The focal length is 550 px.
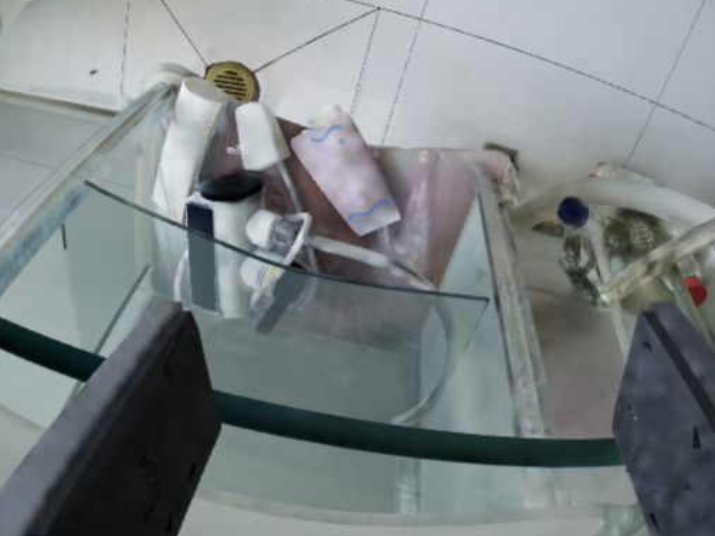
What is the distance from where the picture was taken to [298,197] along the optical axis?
0.566m

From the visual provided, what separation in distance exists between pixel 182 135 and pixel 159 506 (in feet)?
1.611

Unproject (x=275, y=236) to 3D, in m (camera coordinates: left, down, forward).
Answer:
(0.079, -0.030, 0.523)

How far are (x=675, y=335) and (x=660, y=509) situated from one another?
23mm

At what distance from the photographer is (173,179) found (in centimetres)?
54.7

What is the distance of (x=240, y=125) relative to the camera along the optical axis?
495mm

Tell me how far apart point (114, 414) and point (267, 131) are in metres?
0.457

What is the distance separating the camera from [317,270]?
2.027 ft

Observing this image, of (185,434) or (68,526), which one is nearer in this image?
(68,526)

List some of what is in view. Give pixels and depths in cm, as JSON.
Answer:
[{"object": "pale pink packet", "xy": [334, 145], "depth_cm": 50.4}]

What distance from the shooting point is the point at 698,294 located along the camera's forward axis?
2.152 feet

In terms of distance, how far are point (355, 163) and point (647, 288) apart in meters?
0.531

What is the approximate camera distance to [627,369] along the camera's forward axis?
7.5 cm

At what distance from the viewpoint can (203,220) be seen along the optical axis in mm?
518

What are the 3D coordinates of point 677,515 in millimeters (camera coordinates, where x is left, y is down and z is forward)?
(-37, 30, 53)

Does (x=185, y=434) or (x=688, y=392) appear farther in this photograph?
(x=185, y=434)

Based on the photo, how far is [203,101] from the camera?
478mm
